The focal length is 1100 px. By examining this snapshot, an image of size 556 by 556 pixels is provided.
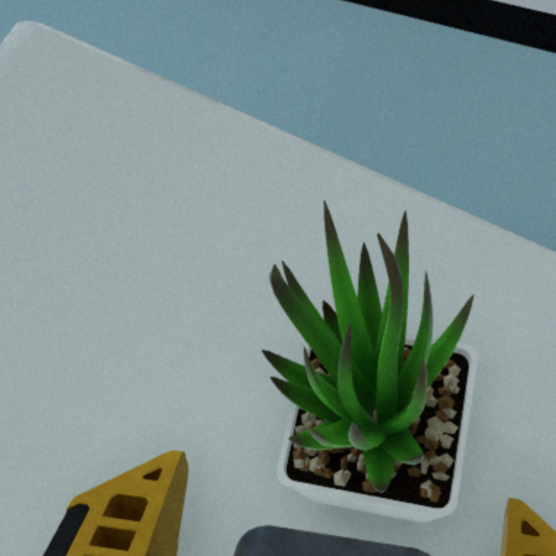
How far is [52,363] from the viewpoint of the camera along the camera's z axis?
382mm

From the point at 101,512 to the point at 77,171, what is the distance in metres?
0.155

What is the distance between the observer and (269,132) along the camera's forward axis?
1.352ft

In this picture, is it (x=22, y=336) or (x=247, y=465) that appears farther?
(x=22, y=336)

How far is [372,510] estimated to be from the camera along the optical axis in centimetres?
34.1

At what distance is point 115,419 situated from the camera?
0.372 metres

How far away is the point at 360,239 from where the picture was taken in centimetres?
39.1

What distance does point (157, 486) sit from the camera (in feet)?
1.016

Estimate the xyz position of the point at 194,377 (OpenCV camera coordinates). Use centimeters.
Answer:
(-2.8, 3.4, 37.6)

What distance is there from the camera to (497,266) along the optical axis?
1.254ft

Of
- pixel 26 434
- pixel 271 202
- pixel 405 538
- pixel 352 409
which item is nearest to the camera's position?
pixel 352 409

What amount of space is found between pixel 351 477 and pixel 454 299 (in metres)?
0.088

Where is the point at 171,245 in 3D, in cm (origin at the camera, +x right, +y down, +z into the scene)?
(-3.9, -1.2, 39.7)

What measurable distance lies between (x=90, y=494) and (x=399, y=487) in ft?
0.284

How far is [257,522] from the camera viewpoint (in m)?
0.354

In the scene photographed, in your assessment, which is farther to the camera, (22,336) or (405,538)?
(22,336)

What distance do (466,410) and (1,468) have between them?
0.514 feet
